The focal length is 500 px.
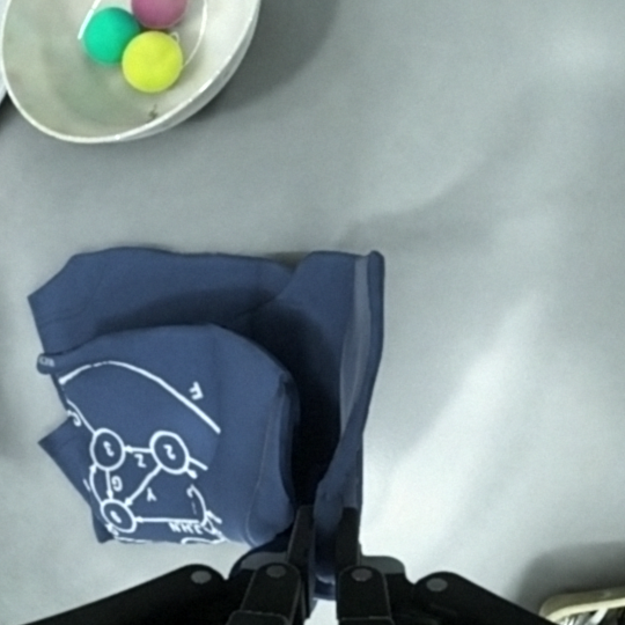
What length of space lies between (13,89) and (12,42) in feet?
0.130

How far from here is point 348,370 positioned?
212mm

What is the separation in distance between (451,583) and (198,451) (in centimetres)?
20.1

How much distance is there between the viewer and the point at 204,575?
11.5 cm

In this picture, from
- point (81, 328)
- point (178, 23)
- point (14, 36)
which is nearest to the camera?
point (14, 36)

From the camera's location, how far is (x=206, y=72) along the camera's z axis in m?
0.288

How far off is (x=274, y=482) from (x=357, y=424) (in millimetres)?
71

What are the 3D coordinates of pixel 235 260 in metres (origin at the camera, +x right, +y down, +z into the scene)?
(-0.049, -0.032, 0.314)

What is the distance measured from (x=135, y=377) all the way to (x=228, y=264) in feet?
0.303

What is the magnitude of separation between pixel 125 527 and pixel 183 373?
0.420 ft

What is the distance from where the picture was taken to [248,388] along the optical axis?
0.253 meters

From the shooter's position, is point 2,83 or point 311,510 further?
point 2,83

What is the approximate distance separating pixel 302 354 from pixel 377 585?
167 millimetres

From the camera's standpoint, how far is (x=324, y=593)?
169 millimetres

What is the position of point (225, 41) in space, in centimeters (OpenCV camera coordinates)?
(-6.0, -17.1, 28.3)

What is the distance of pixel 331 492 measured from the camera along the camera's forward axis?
6.19 inches

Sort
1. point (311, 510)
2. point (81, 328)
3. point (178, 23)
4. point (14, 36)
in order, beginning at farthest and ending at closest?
point (81, 328) > point (178, 23) > point (14, 36) > point (311, 510)

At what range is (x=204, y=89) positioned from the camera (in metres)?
0.233

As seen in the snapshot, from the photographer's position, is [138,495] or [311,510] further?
[138,495]

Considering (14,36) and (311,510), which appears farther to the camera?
(14,36)

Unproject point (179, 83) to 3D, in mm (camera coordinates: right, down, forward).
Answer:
(-90, -146, 295)

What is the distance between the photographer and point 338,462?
0.161 meters

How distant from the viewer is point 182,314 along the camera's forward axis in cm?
32.2
